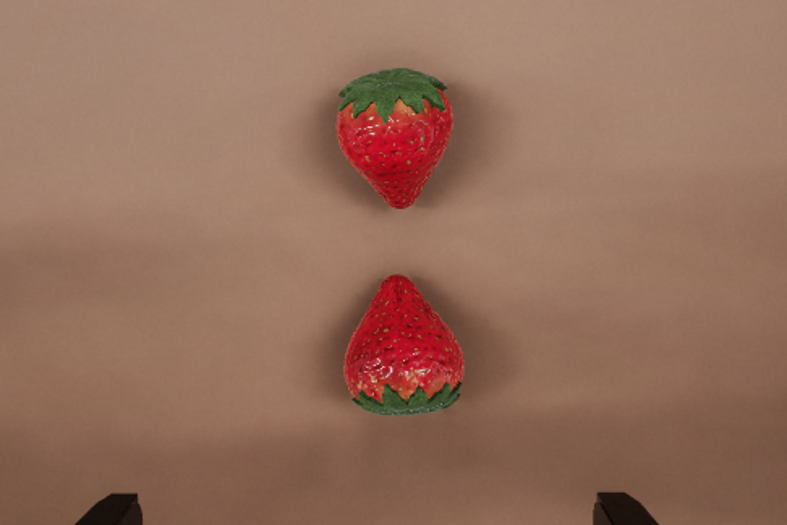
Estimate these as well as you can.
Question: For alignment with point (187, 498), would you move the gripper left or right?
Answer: left

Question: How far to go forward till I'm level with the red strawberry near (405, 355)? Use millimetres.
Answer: 41 millimetres

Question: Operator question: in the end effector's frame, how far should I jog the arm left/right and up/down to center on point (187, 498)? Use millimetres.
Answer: left 61 millimetres, then down 35 millimetres

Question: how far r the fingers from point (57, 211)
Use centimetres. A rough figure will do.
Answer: 13 centimetres

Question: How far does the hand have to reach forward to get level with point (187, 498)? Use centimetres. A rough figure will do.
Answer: 7 centimetres

